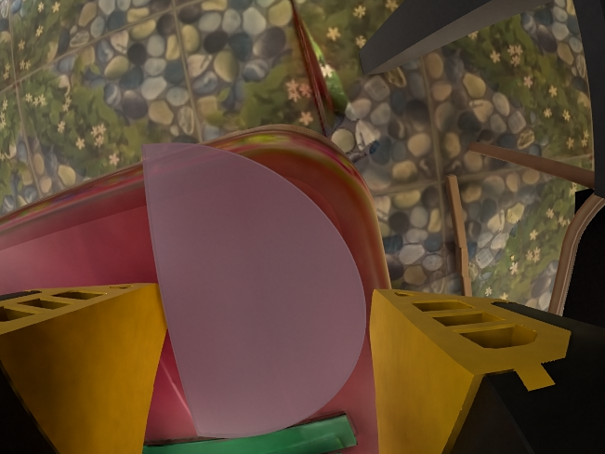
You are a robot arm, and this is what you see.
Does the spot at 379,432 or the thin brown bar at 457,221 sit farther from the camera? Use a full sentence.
Between the thin brown bar at 457,221 and the spot at 379,432, the one that lies farther from the camera is the thin brown bar at 457,221.
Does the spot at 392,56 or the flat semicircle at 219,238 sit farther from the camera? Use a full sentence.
Between the flat semicircle at 219,238 and the spot at 392,56, the one that lies farther from the camera is the spot at 392,56.
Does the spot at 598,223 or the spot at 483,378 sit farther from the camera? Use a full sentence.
Between the spot at 483,378 and the spot at 598,223, the one that lies farther from the camera is the spot at 598,223.
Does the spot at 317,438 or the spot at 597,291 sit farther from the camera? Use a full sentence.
Between the spot at 597,291 and the spot at 317,438, the one that lies farther from the camera is the spot at 597,291.
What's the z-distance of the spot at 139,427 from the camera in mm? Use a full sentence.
In this image, the depth of the spot at 139,427 is roughly 68 mm.
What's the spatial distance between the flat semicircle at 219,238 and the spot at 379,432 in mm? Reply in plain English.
Straight-line distance, the flat semicircle at 219,238 to the spot at 379,432: 60 mm.
